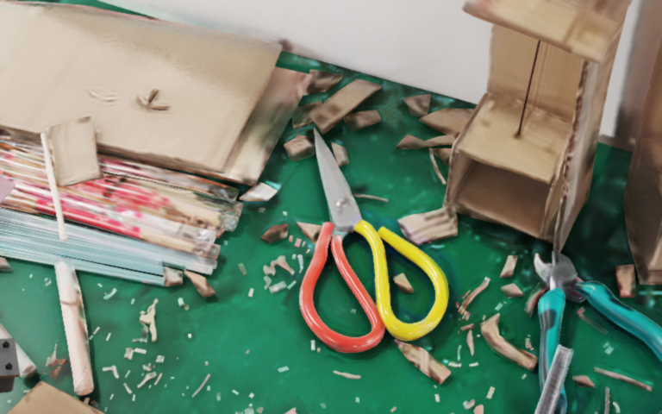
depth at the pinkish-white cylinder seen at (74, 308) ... 768 mm
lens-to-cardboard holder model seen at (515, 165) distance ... 794 mm
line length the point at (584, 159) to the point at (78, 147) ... 428 mm
